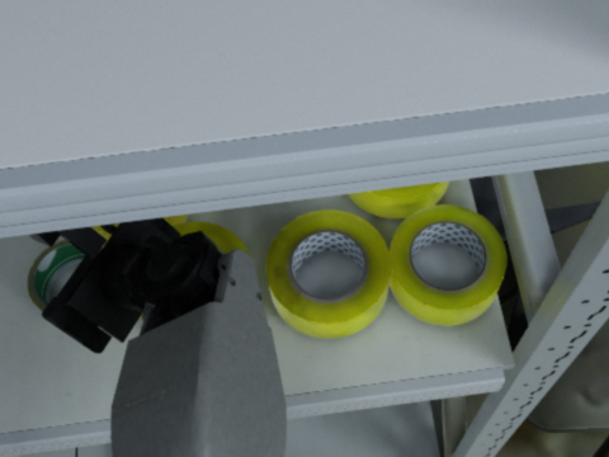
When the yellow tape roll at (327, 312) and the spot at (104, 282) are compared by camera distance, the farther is the yellow tape roll at (327, 312).
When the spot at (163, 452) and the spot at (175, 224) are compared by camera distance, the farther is the spot at (175, 224).
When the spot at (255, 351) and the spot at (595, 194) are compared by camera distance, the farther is the spot at (595, 194).
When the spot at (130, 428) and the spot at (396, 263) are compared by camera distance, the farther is the spot at (396, 263).
